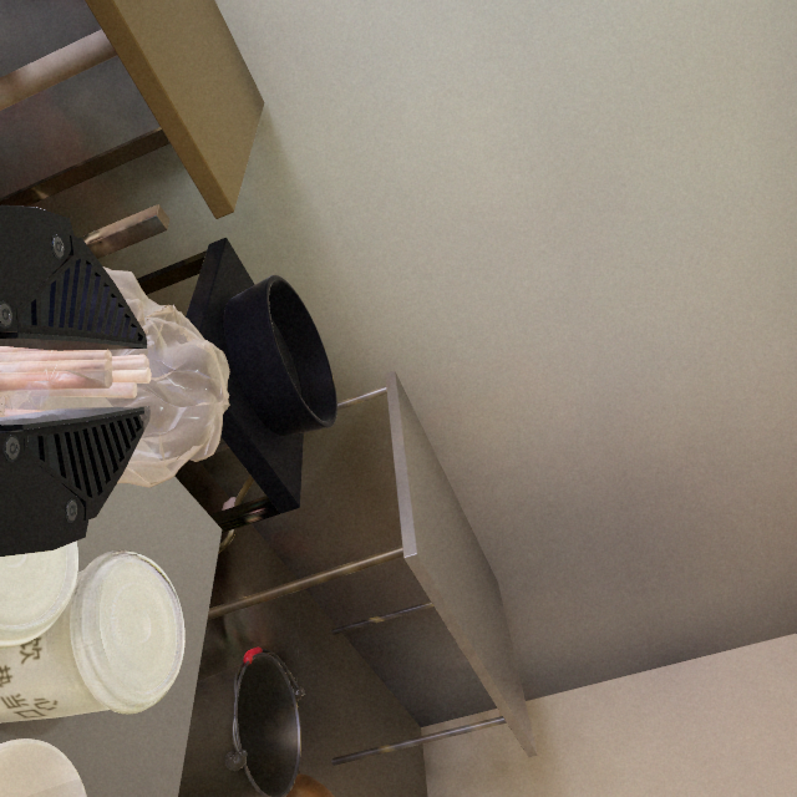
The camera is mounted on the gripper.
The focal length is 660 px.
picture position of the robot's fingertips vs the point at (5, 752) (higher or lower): Higher
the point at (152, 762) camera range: 47.2 cm
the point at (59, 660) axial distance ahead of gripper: 11.0 cm
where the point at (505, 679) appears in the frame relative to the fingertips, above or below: Below
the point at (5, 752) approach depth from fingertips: 5.8 cm
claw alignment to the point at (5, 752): 6.9 cm left, 15.2 cm down
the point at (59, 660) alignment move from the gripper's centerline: 7.5 cm left, 13.7 cm down
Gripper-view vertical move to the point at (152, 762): Down
